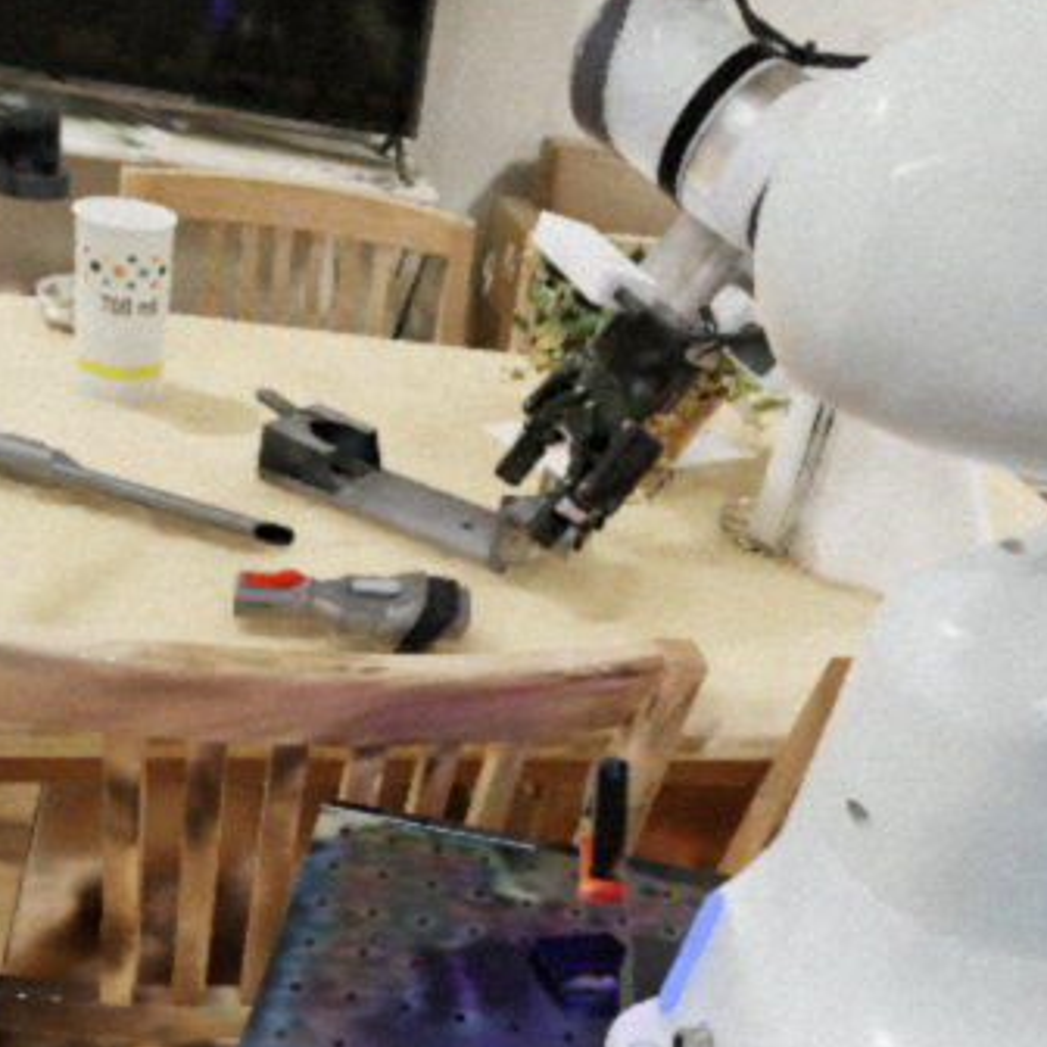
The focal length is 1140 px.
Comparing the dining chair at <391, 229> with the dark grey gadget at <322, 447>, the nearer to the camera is the dark grey gadget.
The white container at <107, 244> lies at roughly 1.02 m from the camera.
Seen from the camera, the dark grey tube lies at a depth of 0.91 m.
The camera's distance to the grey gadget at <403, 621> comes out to 0.81 m.
